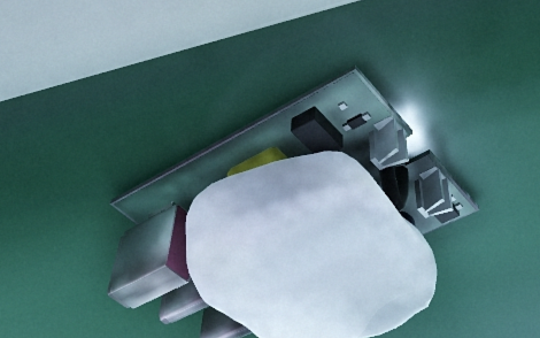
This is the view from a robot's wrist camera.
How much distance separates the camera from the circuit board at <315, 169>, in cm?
About 11.6 centimetres from the camera.

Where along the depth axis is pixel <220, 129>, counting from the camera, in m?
0.131 metres from the camera.

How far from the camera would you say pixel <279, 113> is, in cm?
12.5 centimetres from the camera.

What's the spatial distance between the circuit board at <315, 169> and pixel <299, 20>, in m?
Approximately 0.021 metres.

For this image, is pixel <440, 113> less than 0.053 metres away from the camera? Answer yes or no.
no

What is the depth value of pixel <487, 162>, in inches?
Looks like 5.2 inches.

